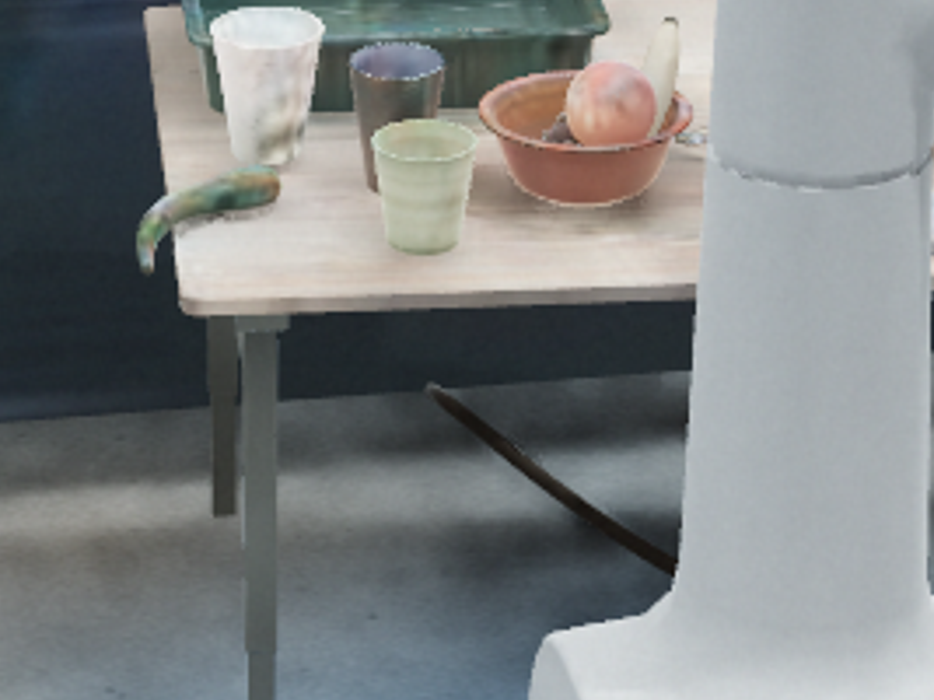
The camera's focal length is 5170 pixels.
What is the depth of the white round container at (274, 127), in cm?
424.8
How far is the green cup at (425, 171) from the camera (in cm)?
418.2
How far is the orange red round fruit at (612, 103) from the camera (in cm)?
396.4
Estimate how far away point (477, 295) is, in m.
3.900
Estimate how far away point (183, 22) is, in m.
4.386
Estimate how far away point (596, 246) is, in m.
3.971
